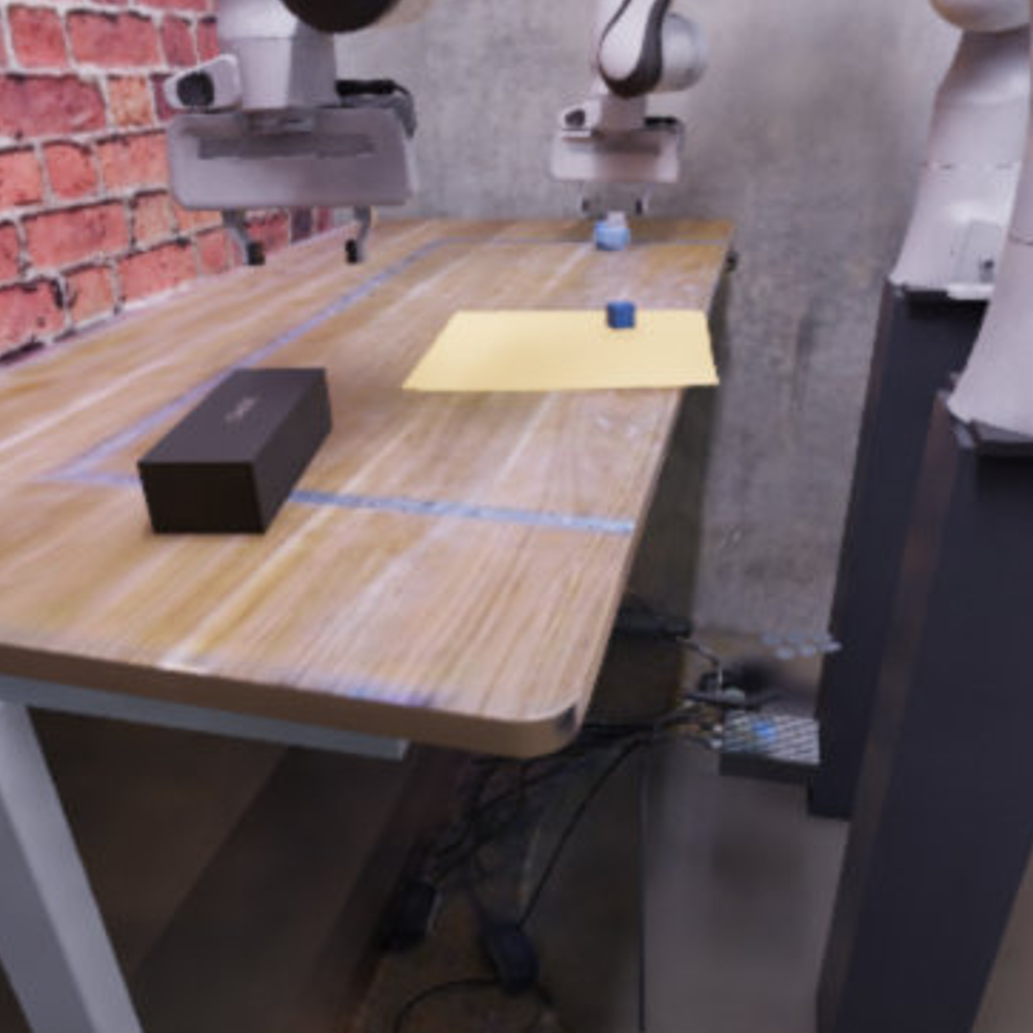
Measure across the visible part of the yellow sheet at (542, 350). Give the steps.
Real size ≈ 30.1 cm
Edge pixels: (430, 350), (709, 350)
Size in pixels = 709 - 430 = 279 px
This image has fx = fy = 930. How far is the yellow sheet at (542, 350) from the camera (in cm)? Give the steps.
Distance = focal length · real size / size in pixels = 930 · 30.1 / 279 = 100.3 cm
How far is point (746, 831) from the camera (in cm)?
155.3
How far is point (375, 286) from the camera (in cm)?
131.8
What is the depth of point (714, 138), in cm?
164.2
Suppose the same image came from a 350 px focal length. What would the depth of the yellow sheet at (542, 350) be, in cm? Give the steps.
Distance = focal length · real size / size in pixels = 350 · 30.1 / 279 = 37.8 cm
